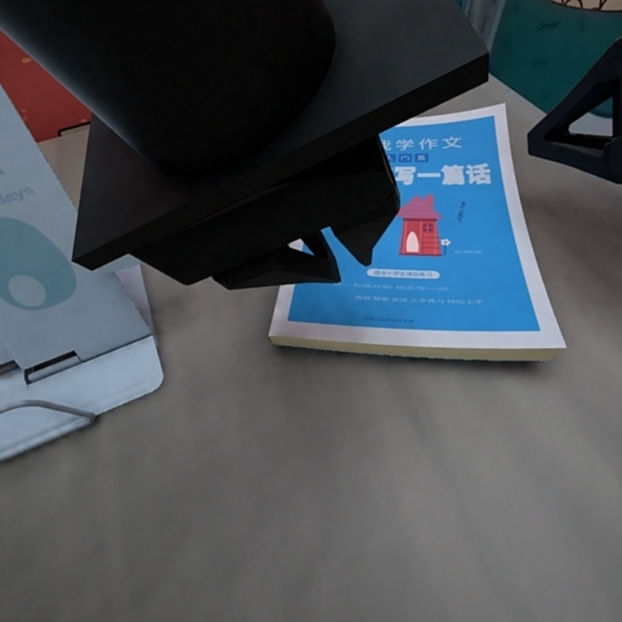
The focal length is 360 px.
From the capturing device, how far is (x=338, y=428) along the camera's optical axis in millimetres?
199

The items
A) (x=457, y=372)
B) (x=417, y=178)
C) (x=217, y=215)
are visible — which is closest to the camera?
(x=217, y=215)

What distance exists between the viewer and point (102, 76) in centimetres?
6.1

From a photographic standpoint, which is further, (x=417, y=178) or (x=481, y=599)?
(x=417, y=178)

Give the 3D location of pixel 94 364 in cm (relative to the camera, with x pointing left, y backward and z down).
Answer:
(13.6, -22.7, 3.3)

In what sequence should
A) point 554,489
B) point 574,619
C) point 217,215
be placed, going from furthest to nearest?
point 554,489 > point 574,619 > point 217,215

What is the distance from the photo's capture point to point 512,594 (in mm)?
155

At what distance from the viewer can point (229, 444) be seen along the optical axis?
0.652 ft

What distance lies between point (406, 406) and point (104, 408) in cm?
17.6

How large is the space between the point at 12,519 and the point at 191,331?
13.2 centimetres

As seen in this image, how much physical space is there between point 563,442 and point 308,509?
134 millimetres

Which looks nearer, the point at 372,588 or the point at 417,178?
the point at 372,588

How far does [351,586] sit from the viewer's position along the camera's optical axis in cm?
16.1

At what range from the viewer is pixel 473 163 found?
0.276 m

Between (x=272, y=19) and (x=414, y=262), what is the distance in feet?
0.610

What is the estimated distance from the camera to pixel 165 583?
16.7 centimetres

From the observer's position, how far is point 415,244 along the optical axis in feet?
0.789

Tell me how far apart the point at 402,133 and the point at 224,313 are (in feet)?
0.702

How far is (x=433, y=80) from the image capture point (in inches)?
2.60

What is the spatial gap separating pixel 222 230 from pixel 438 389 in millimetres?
160

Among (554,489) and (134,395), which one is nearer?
(554,489)

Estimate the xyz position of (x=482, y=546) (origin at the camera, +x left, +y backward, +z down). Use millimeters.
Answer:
(-78, -165, 107)

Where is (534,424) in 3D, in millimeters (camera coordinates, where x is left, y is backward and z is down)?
(-118, -191, 60)
